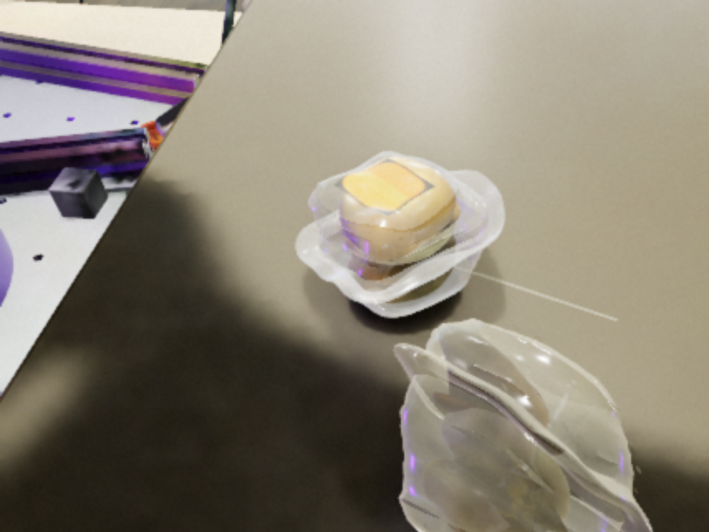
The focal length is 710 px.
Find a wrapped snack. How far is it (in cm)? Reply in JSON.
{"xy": [539, 441], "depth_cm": 10.0}
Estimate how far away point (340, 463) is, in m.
0.139
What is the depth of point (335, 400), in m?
0.149
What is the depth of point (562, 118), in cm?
22.3
